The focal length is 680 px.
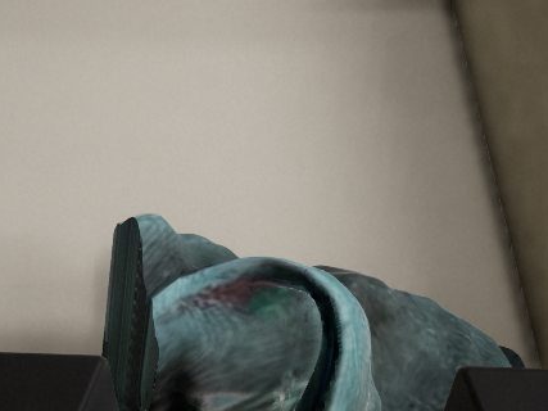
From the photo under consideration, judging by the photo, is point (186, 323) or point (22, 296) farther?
point (22, 296)

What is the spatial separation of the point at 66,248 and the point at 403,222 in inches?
6.25

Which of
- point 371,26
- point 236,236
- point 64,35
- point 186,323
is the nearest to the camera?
point 186,323

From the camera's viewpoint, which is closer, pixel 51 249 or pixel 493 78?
pixel 51 249

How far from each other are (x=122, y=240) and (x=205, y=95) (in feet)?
0.444

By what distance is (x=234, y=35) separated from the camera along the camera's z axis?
1.161 feet

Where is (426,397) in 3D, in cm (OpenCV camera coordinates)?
(5.2, 6.5, 22.9)

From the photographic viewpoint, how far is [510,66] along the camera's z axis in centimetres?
33.8

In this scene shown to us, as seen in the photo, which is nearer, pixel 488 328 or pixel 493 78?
pixel 488 328

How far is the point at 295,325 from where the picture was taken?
0.167 meters

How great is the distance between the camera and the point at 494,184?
1.154 feet

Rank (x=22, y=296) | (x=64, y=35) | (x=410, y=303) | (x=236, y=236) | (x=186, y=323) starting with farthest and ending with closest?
(x=64, y=35), (x=236, y=236), (x=22, y=296), (x=410, y=303), (x=186, y=323)

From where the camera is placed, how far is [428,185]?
343mm

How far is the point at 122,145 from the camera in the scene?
1.039 feet

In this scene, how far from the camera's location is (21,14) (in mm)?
332

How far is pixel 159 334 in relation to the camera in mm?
172

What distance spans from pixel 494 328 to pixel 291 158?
12.7 centimetres

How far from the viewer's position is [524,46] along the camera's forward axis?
1.068 ft

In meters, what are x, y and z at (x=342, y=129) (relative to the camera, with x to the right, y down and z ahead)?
(0.035, -0.039, 0.345)

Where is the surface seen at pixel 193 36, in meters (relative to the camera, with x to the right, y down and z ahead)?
(-0.042, -0.087, 0.348)

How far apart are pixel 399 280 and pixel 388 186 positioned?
49 mm

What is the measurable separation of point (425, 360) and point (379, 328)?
0.021 m

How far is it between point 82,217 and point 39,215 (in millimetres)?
18
